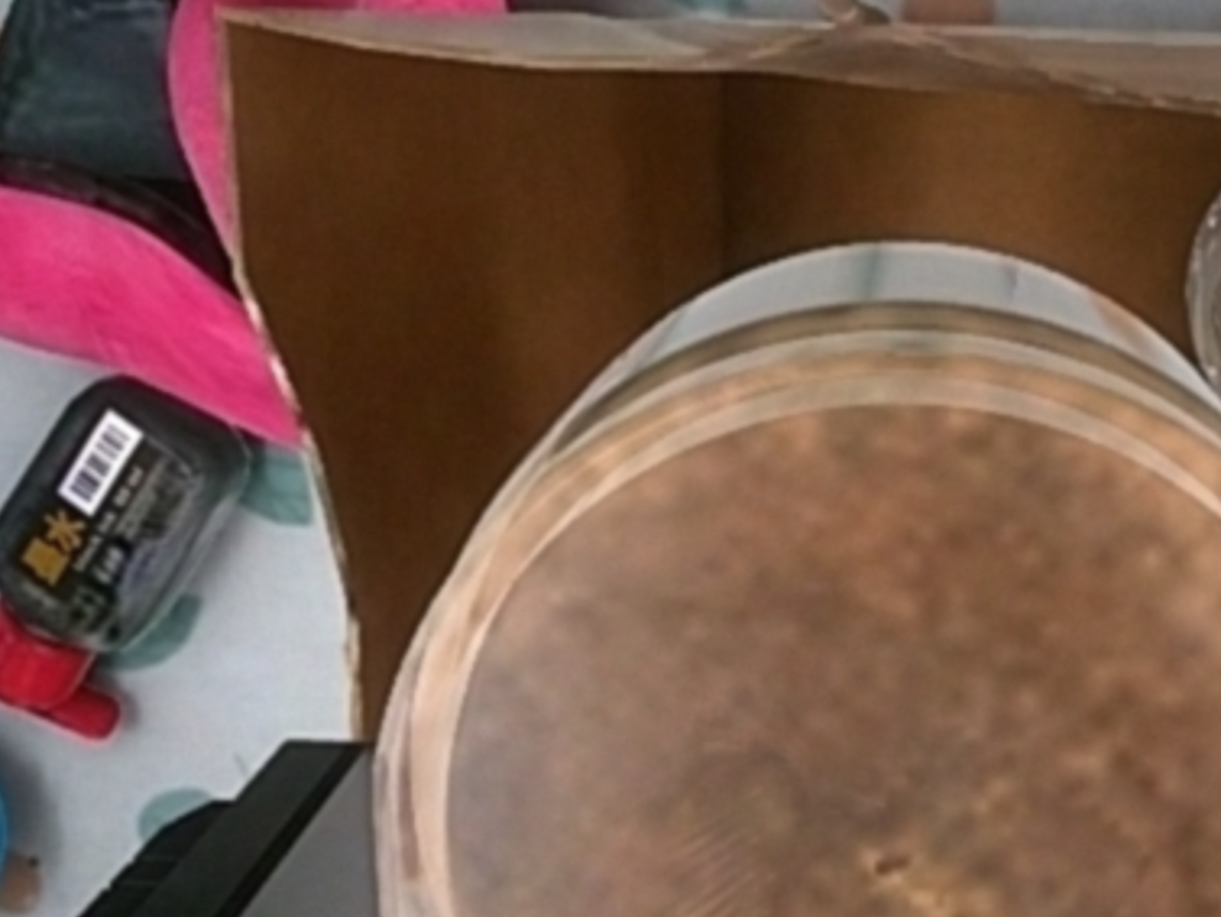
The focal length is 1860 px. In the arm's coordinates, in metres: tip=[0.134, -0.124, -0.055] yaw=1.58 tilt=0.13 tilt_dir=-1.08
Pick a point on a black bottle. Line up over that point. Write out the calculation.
Black bottle: pixel (92, 523)
Where the gripper would land: (903, 820)
Error right in the image ≈ -0.238 m
Error up in the image ≈ -0.077 m (measured in the arm's xy plane; from this camera angle, the point appears above the landing spot)
Image right, in the arm's axes = (cos(yaw), sin(yaw)) = (cos(1.58), sin(1.58)) = (-0.009, 1.000)
Image up, in the arm's axes = (-sin(yaw), cos(yaw)) = (-1.000, -0.009)
Move = error right × image right + error up × image up = -0.238 × (-0.009, 1.000) + (-0.077) × (-1.000, -0.009) = (0.079, -0.237) m
New position = tip + move = (0.134, -0.124) + (0.079, -0.237) = (0.213, -0.361) m
Length of the move = √(0.079² + (-0.237)²) = 0.250 m
Already lined up (within 0.02 m)? 0.250 ≥ 0.02, so no
